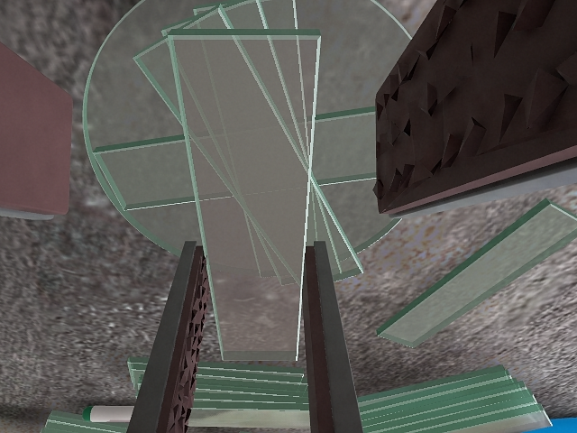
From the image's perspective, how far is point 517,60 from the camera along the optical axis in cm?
2.7

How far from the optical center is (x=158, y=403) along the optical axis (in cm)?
8.1

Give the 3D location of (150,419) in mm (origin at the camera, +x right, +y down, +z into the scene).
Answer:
(-28, 41, 78)

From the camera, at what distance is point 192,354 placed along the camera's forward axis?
99 millimetres

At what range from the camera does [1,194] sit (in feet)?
0.151

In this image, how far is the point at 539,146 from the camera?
0.082 feet

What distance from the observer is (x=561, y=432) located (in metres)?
0.330

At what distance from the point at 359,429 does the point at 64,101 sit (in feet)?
0.260

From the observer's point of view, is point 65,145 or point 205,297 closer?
point 65,145

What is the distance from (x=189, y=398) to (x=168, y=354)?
0.015 metres

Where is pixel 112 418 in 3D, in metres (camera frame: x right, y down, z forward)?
(-0.138, 0.158, 0.305)

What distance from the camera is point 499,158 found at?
29mm

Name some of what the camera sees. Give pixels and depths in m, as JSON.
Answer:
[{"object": "clear glass strips", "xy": [233, 96], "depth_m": 0.083}, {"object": "single glass strip", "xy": [437, 305], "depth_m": 0.227}]

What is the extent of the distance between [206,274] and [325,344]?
4.5 centimetres

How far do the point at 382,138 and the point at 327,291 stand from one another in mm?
56

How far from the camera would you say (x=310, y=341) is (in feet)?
0.316

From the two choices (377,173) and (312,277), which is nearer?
(377,173)
